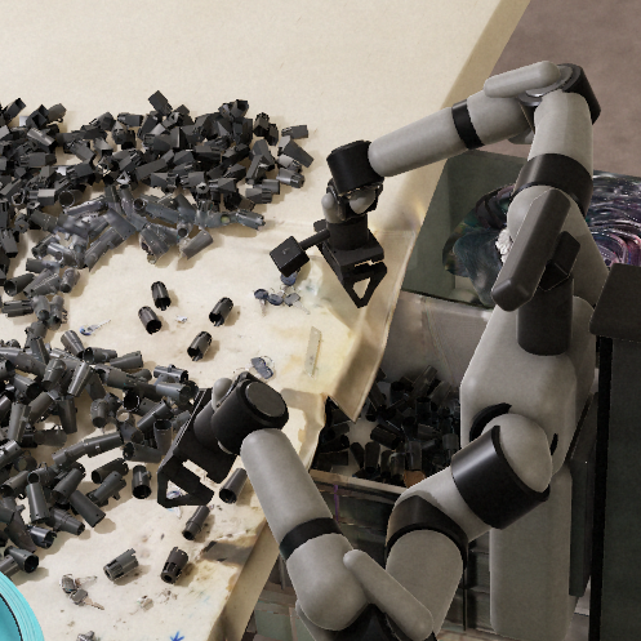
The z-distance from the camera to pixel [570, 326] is 2.2 m.
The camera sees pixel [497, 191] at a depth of 3.3 m.
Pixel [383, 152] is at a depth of 2.6 m.
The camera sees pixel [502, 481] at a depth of 2.1 m.
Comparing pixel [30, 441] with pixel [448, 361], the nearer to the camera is pixel [30, 441].
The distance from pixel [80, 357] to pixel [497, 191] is 0.8 m.
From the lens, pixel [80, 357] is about 2.8 m away.
